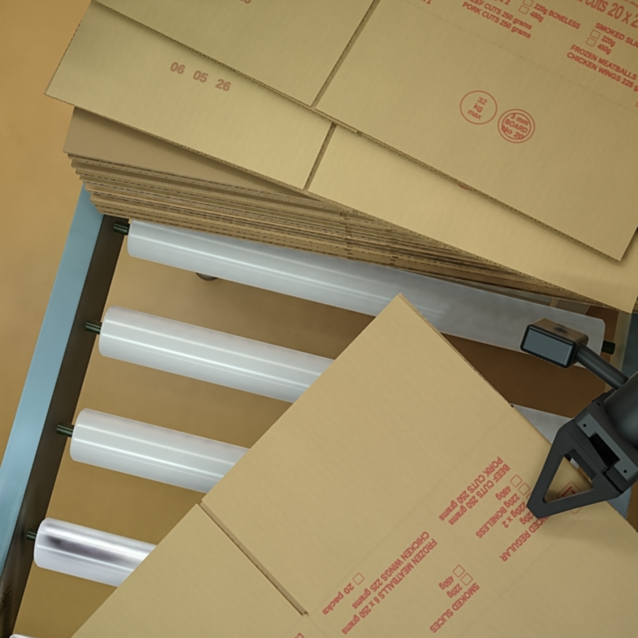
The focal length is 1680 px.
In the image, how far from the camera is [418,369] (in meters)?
1.36

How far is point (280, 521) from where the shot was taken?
138.8cm

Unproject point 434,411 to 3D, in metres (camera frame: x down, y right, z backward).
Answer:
(0.075, 0.093, -1.356)

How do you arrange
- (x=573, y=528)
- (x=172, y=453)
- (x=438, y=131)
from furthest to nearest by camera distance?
(x=172, y=453) > (x=438, y=131) > (x=573, y=528)

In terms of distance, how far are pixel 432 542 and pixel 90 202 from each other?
1.591 ft

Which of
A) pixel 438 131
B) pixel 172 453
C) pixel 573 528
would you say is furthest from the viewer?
pixel 172 453

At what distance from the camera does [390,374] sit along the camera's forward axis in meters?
1.37

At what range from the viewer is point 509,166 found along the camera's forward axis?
4.646ft

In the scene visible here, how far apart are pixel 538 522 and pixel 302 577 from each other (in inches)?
7.90

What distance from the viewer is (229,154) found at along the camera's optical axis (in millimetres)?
1427

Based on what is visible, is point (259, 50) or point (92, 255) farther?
point (92, 255)

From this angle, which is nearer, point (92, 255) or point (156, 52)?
point (156, 52)

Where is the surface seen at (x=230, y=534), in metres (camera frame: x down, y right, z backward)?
(0.180, -0.074, -1.402)

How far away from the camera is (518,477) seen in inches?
52.60

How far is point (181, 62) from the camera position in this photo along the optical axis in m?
1.45

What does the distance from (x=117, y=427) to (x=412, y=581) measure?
0.34 metres

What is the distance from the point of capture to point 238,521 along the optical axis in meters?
1.40

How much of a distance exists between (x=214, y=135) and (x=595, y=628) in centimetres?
51.6

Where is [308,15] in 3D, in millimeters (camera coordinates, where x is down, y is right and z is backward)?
(-264, -9, -1461)

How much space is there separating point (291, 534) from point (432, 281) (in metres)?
0.33

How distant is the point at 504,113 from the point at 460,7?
0.11 metres

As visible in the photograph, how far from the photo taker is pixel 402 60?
144.7 centimetres

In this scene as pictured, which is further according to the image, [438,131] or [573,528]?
[438,131]
